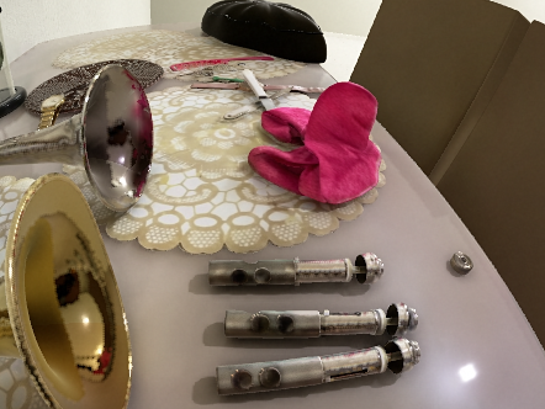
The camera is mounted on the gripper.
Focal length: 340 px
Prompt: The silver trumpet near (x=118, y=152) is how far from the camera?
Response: 0.285 m

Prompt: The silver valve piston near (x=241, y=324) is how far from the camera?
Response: 0.187 m

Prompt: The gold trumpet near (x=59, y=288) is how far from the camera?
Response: 0.158 m

